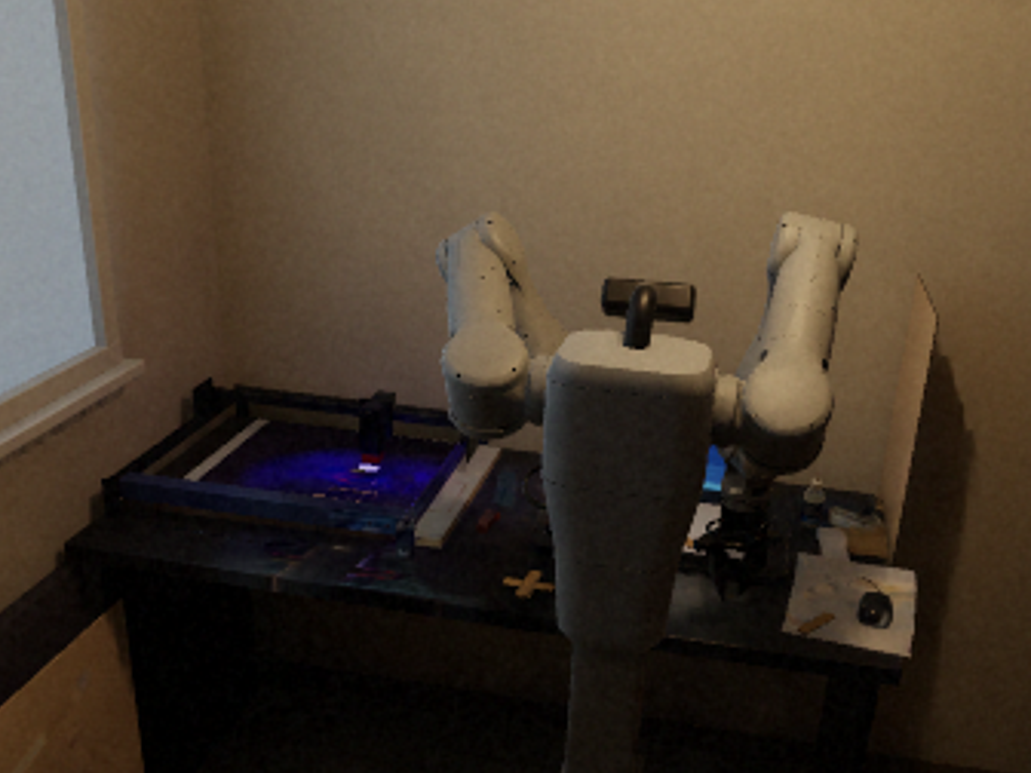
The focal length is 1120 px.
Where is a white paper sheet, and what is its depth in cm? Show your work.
Location: (826, 596)
Opposite edges: (792, 590), (914, 614)
Span in the image = √((914 − 792)² + (614 − 590)²) = 124 px
Physical span ≈ 20.9 cm
Distance = focal length × physical span / span in the image = 1120 × 20.9 / 124 = 188.8 cm
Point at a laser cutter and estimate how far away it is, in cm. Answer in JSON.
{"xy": [124, 486], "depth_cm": 204.8}
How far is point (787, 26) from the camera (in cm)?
209.0
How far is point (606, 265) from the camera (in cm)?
232.7
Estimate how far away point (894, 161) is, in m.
2.15
